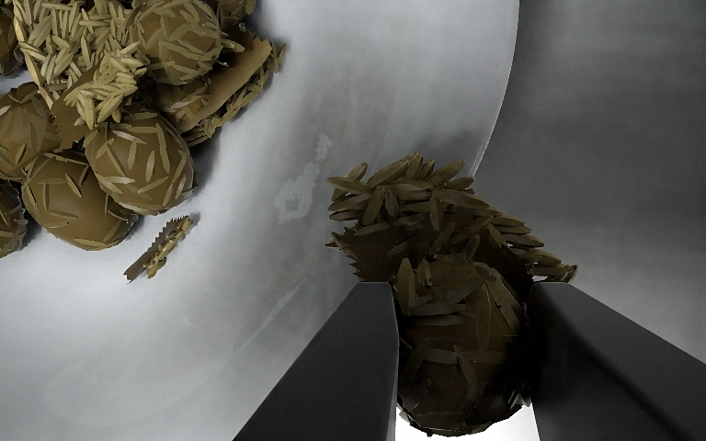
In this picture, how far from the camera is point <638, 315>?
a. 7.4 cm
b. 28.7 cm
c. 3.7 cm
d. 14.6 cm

d.

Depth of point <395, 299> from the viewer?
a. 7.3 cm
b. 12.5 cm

a.

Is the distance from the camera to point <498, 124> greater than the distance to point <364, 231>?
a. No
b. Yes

b.

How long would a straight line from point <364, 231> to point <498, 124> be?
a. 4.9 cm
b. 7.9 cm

b.

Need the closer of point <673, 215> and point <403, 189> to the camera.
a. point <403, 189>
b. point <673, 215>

a.

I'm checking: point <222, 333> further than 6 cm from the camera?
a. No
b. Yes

b.

